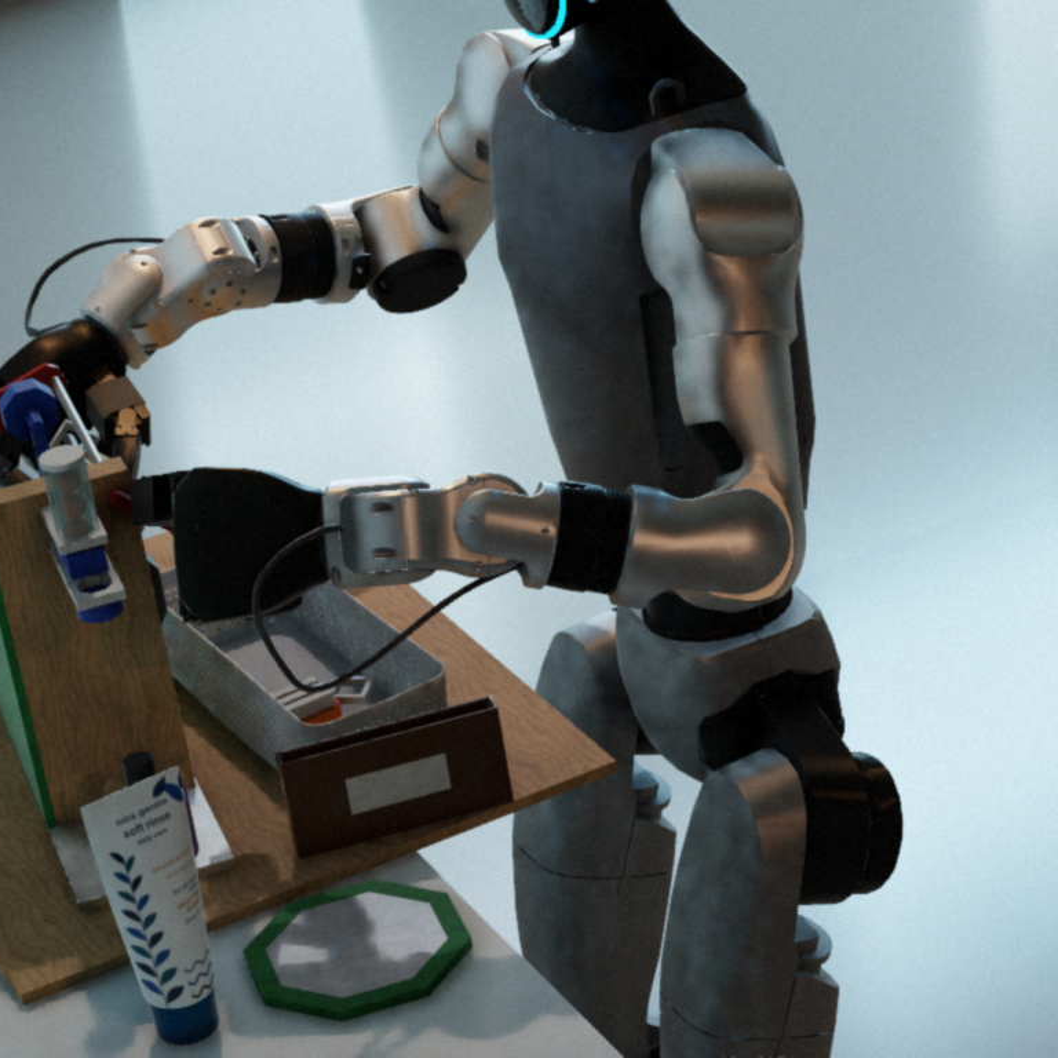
the dark brown box max extent ... 0.13m.
the white squeeze tube width, estimated ... 0.05m.
gripper opening for the dark brown box ... 0.07m.
